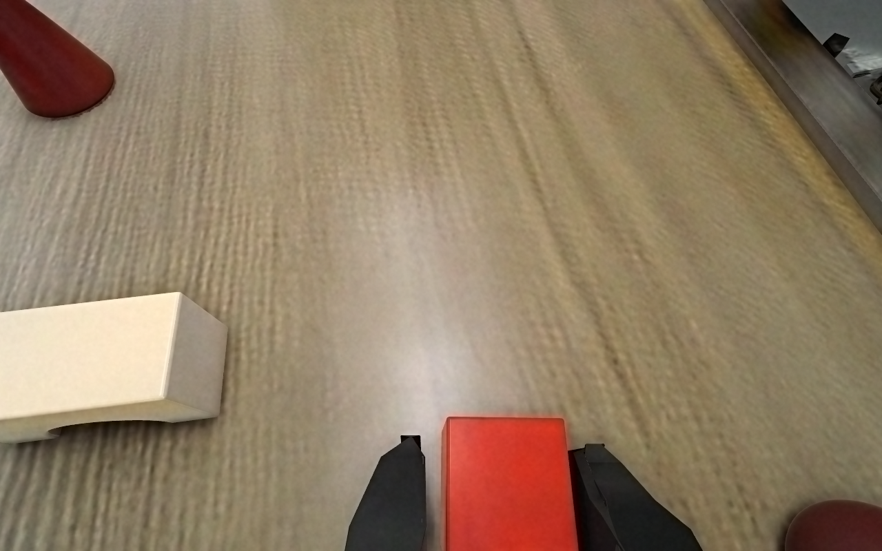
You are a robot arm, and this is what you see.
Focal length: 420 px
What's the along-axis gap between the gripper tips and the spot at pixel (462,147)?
0.094 m
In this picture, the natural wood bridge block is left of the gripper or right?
left
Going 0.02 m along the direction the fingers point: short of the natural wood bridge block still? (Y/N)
N
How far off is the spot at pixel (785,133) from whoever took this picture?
0.179 m
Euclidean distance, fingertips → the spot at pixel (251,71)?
0.200 m
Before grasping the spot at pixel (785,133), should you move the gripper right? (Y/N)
Y
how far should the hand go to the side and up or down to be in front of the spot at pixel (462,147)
left: 0.006 m and up: 0.082 m
